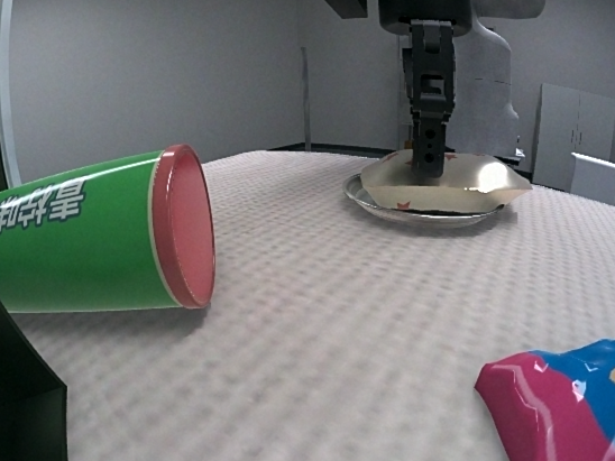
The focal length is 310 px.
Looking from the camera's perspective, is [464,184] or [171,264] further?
[464,184]

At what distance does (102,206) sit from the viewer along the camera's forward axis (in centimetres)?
9.5

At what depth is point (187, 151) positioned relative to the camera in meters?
0.126

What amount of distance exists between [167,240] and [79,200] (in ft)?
0.146

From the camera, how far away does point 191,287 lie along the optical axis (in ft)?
0.368

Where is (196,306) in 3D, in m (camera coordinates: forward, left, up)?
(0.117, 0.045, -0.031)

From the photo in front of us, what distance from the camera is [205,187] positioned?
6.21 inches

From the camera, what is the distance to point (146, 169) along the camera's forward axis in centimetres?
10.3

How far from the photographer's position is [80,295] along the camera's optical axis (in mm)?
101

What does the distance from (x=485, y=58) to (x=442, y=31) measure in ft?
1.295

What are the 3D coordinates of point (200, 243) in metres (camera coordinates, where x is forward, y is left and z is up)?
(0.136, 0.050, -0.006)

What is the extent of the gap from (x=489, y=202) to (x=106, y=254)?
0.235 metres

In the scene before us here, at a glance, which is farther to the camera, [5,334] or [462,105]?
[462,105]

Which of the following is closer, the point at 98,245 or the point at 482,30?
the point at 98,245

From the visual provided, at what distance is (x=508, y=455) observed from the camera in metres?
0.056

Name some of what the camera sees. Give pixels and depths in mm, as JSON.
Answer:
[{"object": "green chip can", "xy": [20, 248], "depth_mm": 90}]

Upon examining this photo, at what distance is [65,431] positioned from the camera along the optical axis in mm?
66

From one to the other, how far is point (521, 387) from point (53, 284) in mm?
172
